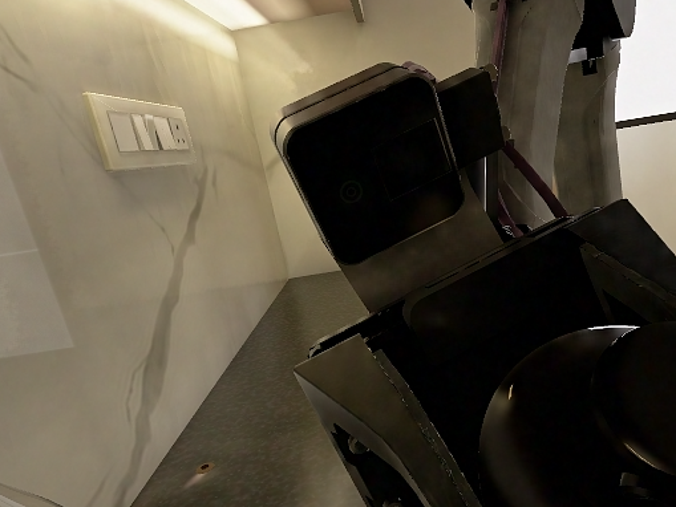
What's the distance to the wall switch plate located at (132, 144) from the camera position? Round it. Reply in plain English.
The wall switch plate located at (132, 144) appears at a camera distance of 27 inches.
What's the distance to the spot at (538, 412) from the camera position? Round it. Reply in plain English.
The spot at (538, 412) appears at a camera distance of 3 inches.
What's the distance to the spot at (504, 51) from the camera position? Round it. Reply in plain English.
The spot at (504, 51) appears at a camera distance of 12 inches.
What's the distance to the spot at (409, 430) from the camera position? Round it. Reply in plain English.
The spot at (409, 430) appears at a camera distance of 4 inches.
